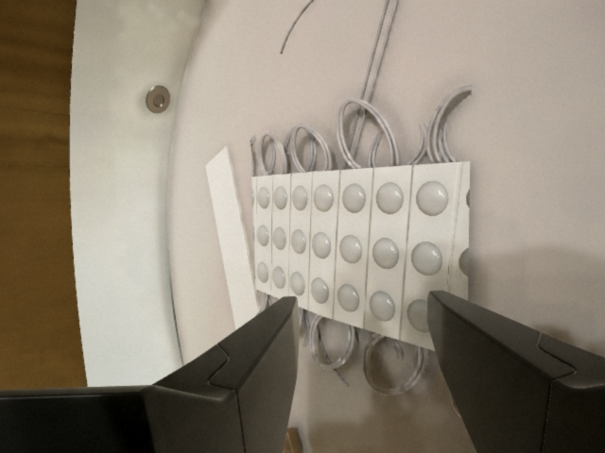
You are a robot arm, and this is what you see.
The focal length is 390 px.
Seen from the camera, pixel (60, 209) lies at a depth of 0.402 m.
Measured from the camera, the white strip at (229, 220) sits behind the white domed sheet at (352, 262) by 0.106 m.
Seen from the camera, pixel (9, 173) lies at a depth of 0.362 m.
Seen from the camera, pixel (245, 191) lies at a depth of 0.277 m.
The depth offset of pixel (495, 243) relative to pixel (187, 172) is -0.214 m.
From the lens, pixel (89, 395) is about 0.036 m away.
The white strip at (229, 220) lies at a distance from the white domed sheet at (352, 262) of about 0.134 m.
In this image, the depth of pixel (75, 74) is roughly 0.299 m.
